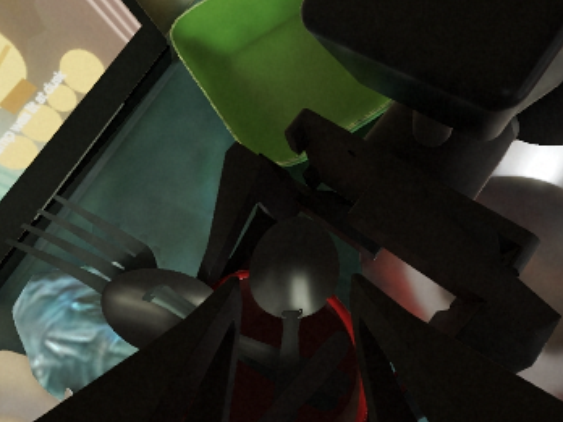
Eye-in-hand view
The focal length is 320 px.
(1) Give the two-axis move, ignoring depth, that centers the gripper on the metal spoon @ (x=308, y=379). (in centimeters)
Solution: right by 0.6 cm and down by 7.1 cm
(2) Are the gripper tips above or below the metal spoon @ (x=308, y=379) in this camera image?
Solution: above
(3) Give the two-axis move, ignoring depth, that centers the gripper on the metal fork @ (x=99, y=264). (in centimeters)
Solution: left by 7.3 cm and up by 0.5 cm
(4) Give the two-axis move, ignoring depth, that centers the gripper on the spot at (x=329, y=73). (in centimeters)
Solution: right by 3.7 cm and up by 5.2 cm
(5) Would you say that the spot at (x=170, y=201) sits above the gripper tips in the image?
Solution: yes
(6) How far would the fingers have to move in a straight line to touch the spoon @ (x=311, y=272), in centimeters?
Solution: 1.8 cm
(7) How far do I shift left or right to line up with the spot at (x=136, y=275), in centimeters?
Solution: left by 6.0 cm
